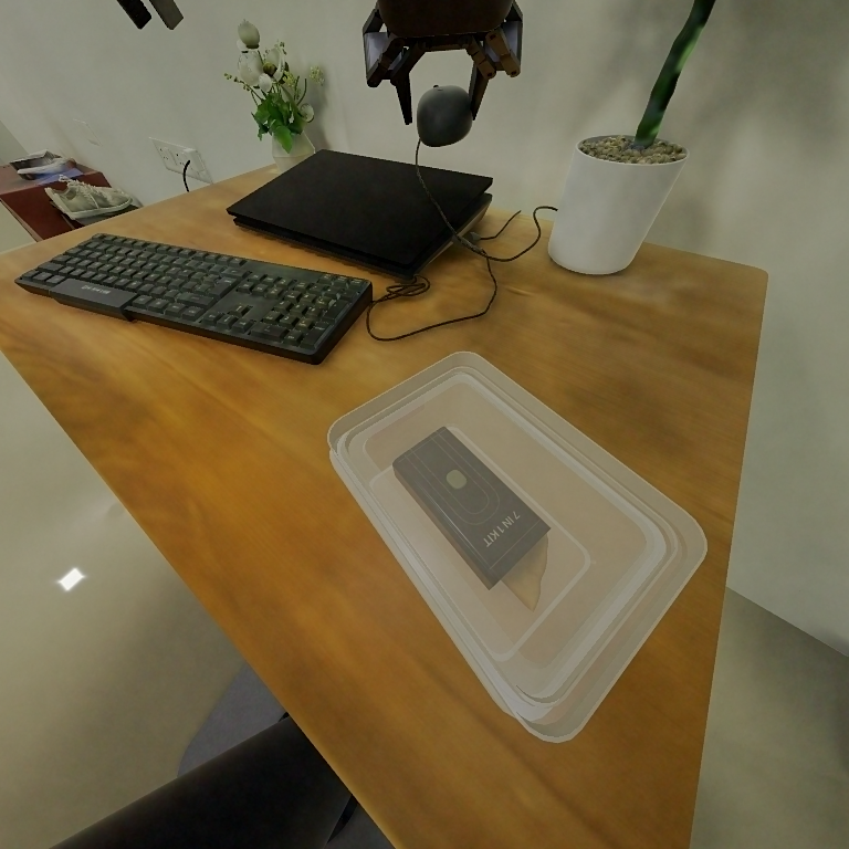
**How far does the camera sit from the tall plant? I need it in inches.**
11.7in

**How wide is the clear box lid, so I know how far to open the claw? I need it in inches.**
4.4in

